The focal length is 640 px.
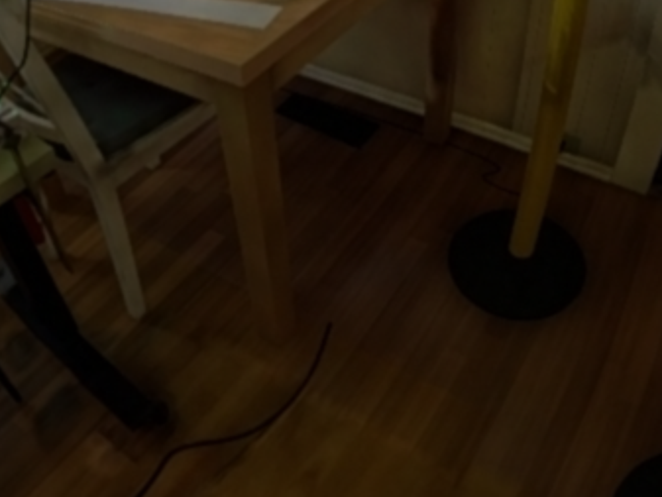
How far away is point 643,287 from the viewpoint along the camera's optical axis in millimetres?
1480

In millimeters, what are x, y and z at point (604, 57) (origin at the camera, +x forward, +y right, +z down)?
(1507, 713, -462)

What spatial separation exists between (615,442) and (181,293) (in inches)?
41.00

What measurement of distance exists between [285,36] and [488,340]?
83.4cm

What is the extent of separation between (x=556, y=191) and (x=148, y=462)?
124.5cm

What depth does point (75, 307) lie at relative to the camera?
1.49 metres

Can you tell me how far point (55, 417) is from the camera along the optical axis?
1.29 meters

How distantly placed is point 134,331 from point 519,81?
1.21 meters

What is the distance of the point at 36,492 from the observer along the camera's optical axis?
1.17 meters

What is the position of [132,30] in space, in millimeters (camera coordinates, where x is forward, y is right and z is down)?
(939, -312, -341)

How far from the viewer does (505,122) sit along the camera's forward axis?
1.83m

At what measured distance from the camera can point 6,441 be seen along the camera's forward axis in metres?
1.24

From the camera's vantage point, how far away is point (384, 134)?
6.239 feet

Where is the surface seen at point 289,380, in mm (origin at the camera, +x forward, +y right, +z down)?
(1365, -84, 283)

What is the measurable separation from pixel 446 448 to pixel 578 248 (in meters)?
0.62

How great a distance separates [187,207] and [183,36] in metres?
0.85

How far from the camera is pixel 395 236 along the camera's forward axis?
64.18 inches

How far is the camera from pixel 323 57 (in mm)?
2050
